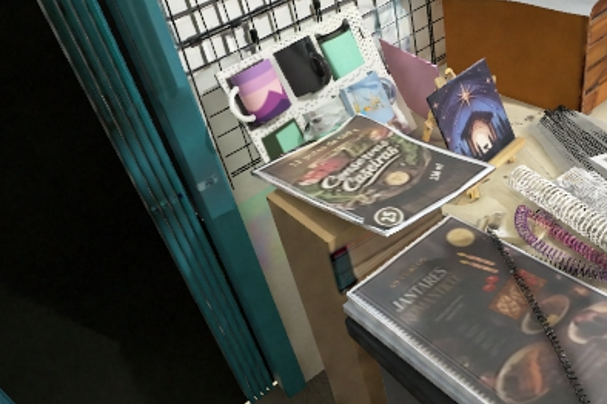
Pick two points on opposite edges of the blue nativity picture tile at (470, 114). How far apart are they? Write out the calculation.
Physical span ≈ 15.2 cm
Edge pixels: (454, 77), (490, 160)
Span in the image = √((490 - 454)² + (160 - 77)²) = 90 px
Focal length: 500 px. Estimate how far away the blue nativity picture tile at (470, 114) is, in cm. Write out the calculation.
Depth = focal length · physical span / span in the image = 500 · 15.2 / 90 = 84.4 cm
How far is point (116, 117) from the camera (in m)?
0.912
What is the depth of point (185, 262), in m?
1.106
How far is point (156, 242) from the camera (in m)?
2.154
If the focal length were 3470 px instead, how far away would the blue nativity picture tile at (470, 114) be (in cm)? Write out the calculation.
Depth = focal length · physical span / span in the image = 3470 · 15.2 / 90 = 586.0 cm
